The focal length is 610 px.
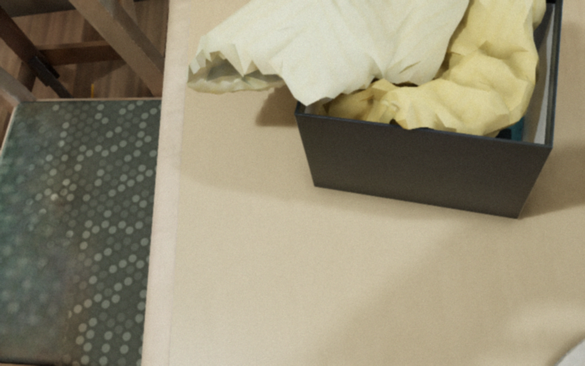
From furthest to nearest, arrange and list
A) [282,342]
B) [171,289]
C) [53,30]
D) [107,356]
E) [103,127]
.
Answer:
[53,30] > [103,127] > [107,356] > [171,289] > [282,342]

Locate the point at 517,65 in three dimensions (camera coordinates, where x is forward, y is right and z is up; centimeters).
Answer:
(38.1, 14.1, 7.4)

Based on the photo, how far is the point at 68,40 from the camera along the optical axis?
1611mm

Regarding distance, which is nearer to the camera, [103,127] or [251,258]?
[251,258]

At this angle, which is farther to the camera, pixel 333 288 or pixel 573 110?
pixel 573 110

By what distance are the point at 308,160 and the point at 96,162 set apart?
558 millimetres

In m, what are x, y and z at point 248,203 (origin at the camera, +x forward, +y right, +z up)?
(0.474, -0.034, -0.016)

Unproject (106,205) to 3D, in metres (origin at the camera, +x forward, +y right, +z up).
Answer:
(0.867, -0.265, -0.032)

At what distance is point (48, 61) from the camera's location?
1367mm

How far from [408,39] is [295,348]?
0.221 meters

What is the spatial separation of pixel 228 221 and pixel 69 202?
48.9 centimetres

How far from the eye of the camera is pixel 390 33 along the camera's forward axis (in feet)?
1.284

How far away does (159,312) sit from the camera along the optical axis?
448 millimetres

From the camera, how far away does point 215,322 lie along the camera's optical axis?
43.8 cm

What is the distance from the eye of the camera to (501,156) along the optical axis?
361mm

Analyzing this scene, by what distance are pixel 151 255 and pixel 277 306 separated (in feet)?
0.364

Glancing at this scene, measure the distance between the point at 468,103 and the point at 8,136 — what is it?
0.794m

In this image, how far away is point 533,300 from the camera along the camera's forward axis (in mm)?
412

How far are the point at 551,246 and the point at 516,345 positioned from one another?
0.075m

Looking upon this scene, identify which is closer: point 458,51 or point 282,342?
point 458,51

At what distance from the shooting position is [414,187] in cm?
43.0

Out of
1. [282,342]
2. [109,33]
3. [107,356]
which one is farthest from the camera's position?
[109,33]

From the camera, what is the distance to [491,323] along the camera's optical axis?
41.0 cm
